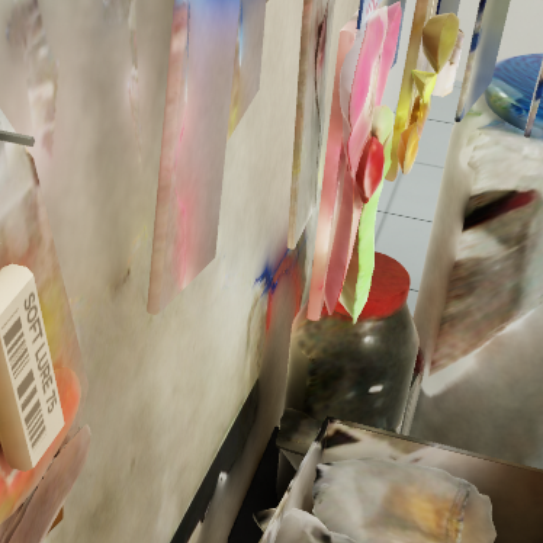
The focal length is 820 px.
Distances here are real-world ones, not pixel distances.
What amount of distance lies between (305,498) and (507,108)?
0.390m

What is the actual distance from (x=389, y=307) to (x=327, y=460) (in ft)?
0.514

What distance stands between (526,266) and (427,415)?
0.239 meters

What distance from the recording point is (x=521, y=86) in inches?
29.23

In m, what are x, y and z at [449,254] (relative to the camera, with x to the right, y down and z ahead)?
(0.176, -0.016, 0.808)

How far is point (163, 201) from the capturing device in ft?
0.795

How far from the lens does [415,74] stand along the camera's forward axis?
28.4 centimetres

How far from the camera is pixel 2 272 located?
18.0cm

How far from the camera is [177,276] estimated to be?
26.4cm

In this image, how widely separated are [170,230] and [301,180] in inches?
6.96

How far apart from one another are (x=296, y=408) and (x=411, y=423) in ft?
0.541

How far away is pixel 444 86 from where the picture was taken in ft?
0.976

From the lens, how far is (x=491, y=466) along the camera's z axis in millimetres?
705

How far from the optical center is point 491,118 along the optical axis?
2.443 feet

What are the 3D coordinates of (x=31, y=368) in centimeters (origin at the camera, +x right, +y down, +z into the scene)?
(-5.5, 2.2, 18.8)

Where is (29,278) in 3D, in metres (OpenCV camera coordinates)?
(-0.053, 0.002, 0.180)

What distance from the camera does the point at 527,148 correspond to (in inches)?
27.83
